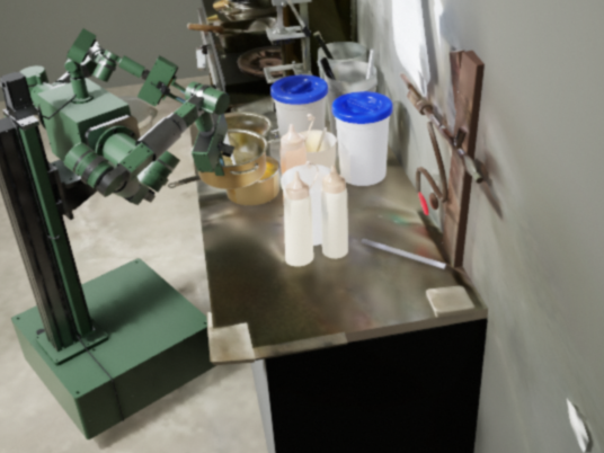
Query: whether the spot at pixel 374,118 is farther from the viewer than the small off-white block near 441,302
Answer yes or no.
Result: Yes.
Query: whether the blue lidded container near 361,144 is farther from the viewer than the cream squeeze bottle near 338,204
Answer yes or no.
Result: Yes.
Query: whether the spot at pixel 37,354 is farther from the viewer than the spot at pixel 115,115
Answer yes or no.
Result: Yes.
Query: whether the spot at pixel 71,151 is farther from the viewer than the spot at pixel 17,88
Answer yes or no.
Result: No.
